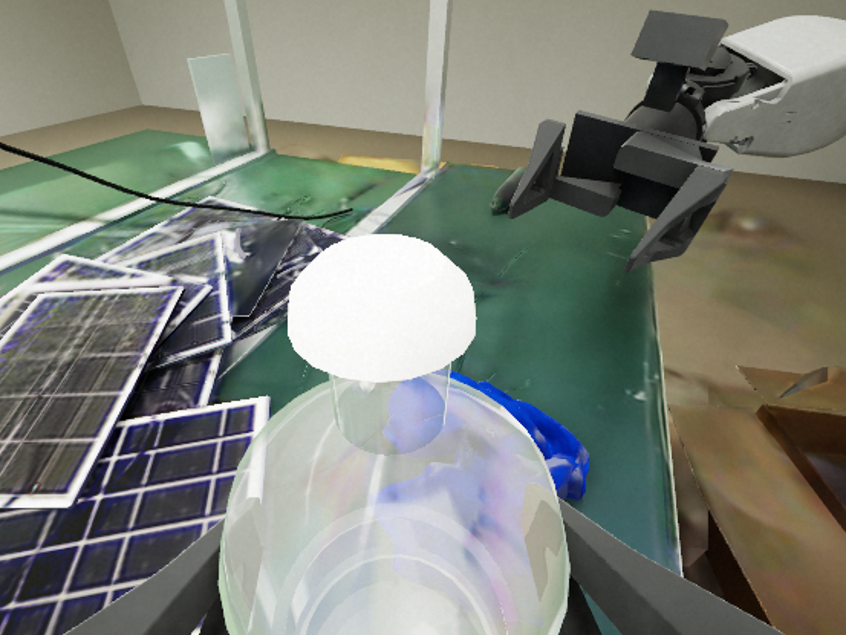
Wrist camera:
What's the along-axis gap between the gripper tips and the solar panel at (107, 341)? Reply in plain English.

The axial distance from the jaws to the solar panel at (107, 341) is 11.3 in.

In which lateral direction, left or right, does the solar panel at (107, 341) sit relative to the gripper? Reply in plain English.

From the hand's current position, the solar panel at (107, 341) is to the left.

